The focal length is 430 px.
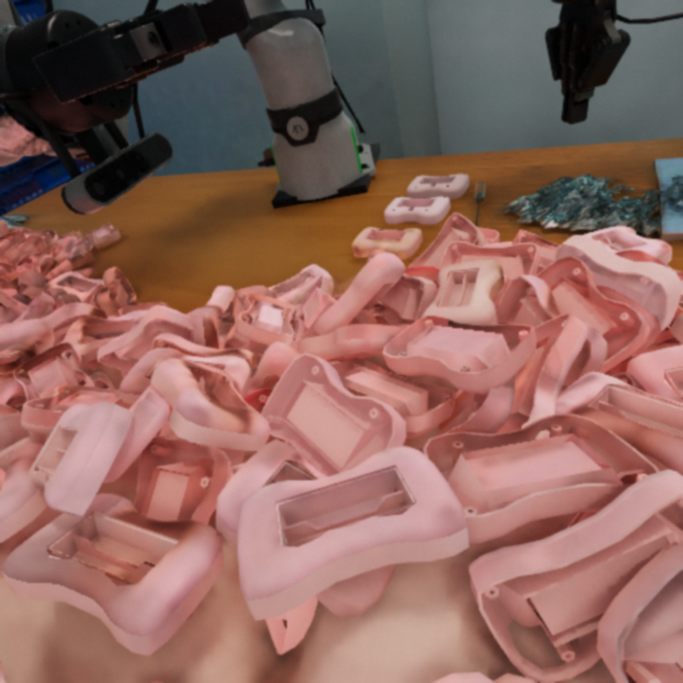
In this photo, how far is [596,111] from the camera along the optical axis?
1232 millimetres

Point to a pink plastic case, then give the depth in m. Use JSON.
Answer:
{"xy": [434, 214], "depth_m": 0.565}

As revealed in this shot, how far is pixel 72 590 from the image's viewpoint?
0.17 metres

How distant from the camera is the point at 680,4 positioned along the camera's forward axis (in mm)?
1016

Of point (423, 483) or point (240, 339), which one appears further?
point (240, 339)

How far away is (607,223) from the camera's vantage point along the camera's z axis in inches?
17.99

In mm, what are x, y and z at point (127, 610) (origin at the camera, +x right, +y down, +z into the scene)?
(-78, 98, 157)

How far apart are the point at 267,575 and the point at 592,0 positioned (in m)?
0.59

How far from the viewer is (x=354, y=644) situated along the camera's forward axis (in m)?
0.16

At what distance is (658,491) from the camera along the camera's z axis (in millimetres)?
143

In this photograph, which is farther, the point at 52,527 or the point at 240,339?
the point at 240,339

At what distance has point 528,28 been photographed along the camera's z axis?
118.5 cm

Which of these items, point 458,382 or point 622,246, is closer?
point 458,382

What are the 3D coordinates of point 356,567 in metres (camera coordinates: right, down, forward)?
(0.005, 0.081, 0.153)

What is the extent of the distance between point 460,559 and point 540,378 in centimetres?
10.1

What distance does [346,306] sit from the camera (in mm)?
336

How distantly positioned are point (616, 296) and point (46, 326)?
0.49 meters

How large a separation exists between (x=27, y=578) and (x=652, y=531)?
0.24 meters
